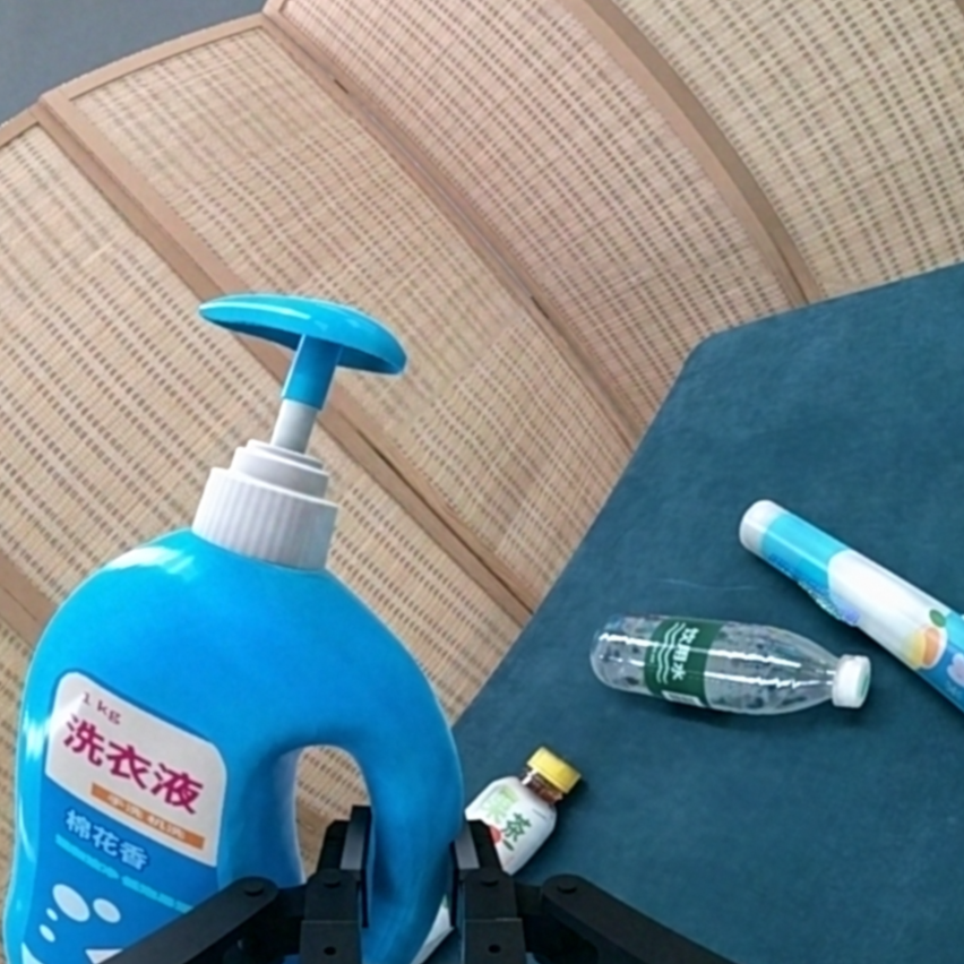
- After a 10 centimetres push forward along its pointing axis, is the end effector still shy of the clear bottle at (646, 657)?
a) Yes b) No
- a
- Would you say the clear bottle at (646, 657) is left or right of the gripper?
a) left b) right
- b
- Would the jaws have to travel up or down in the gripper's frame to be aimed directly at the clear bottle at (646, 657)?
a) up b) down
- b
